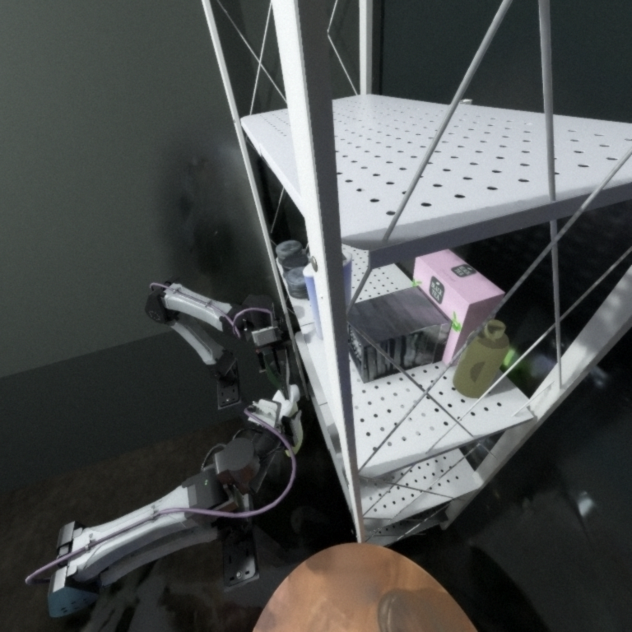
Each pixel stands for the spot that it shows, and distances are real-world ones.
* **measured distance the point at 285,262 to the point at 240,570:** 30 in
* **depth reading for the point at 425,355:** 21 in
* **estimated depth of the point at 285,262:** 32 in
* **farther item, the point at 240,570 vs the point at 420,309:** The point at 240,570
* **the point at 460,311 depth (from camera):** 18 in
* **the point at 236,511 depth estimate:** 24 in
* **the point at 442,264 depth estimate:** 20 in
